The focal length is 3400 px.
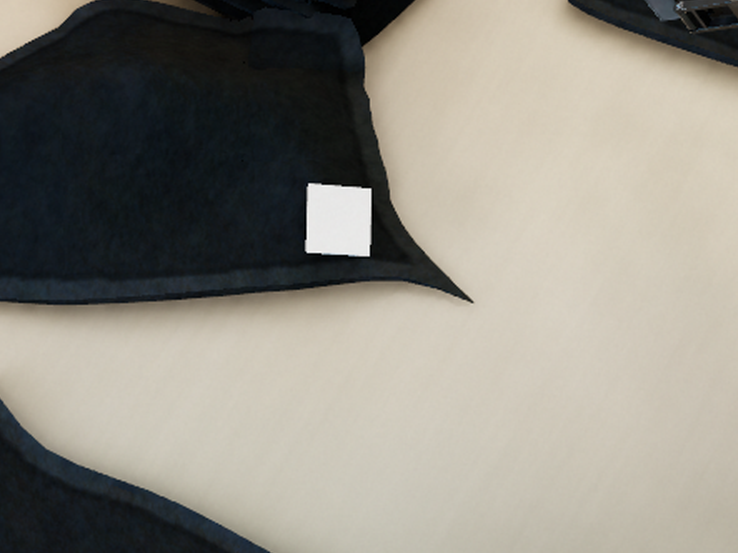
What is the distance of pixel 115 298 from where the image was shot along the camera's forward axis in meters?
1.701

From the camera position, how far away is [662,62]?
180.3 cm

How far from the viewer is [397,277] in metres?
1.717

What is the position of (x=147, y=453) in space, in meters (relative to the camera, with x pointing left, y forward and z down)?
(0.108, 1.665, 0.087)

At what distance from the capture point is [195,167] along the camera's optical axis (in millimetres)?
1719

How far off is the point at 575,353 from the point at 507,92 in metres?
0.163

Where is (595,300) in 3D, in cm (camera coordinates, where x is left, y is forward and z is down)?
(-11.5, 172.2, 1.2)

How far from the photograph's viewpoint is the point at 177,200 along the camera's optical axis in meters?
1.716

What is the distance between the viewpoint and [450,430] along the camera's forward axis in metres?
1.678

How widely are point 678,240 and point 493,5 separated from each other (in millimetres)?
174

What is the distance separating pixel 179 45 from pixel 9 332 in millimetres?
179

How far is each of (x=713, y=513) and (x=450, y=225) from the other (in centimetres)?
20.8

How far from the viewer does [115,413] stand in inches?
65.99

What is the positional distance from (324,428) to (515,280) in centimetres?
13.1

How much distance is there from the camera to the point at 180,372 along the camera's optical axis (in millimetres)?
1690

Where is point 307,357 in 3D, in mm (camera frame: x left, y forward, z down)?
(31, 1698, 40)

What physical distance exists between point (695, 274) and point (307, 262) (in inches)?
7.80

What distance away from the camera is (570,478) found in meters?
1.666
